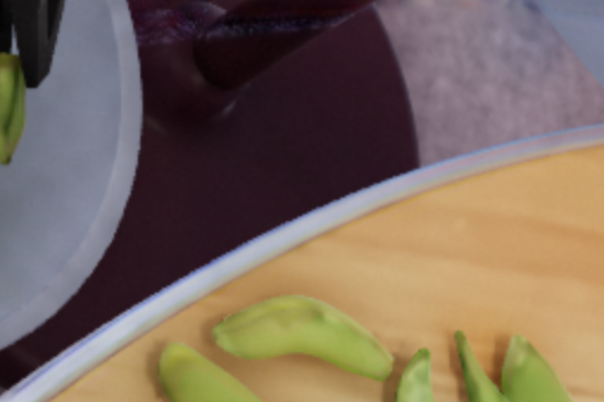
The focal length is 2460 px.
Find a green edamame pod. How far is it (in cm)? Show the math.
Pixel: (13, 93)
Opposite edges: (8, 54), (8, 163)
Span in the image = 163 - 54 = 109 px
True span ≈ 3.3 cm
Depth = focal length · true span / span in the image = 2460 · 3.3 / 109 = 74.5 cm
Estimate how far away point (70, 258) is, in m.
1.059
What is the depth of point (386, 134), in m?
1.666
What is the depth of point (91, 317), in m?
1.466
